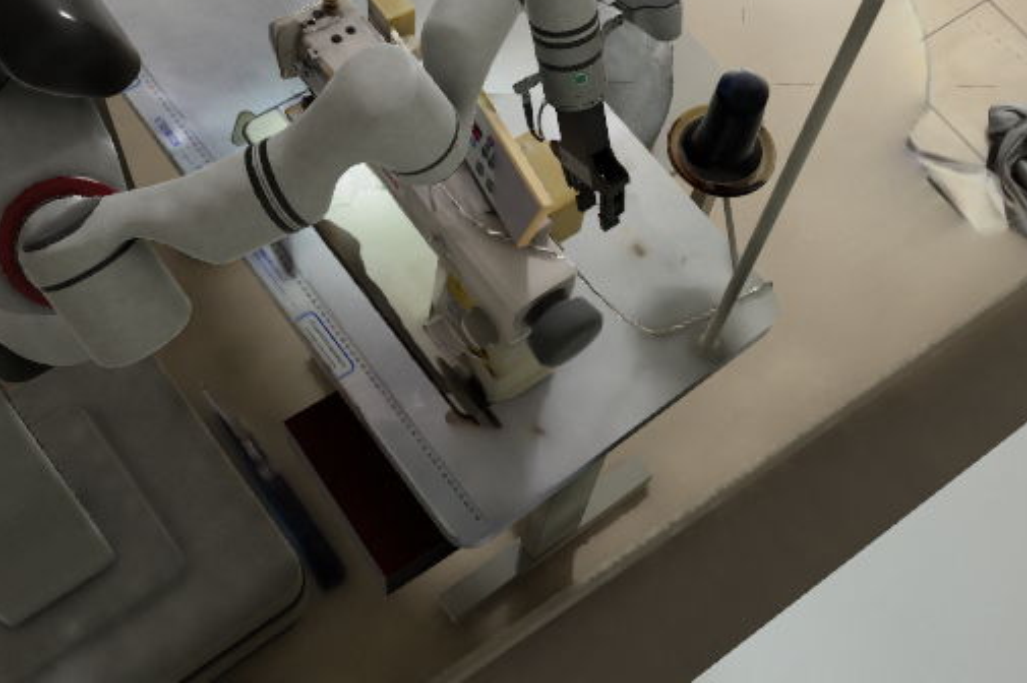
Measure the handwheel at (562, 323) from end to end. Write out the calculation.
Physical size ≈ 7.8 cm
Edge pixels: (530, 351), (590, 300)
Size in the image = √((590 - 530)² + (351 - 300)²) = 79 px
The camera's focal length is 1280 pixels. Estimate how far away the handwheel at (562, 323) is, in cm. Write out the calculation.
Distance = focal length × physical size / size in the image = 1280 × 7.8 / 79 = 126.4 cm
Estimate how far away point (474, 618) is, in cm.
212.3
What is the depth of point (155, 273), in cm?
93.9
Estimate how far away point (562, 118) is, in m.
1.128
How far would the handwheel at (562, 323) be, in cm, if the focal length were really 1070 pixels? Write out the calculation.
Distance = focal length × physical size / size in the image = 1070 × 7.8 / 79 = 105.6 cm
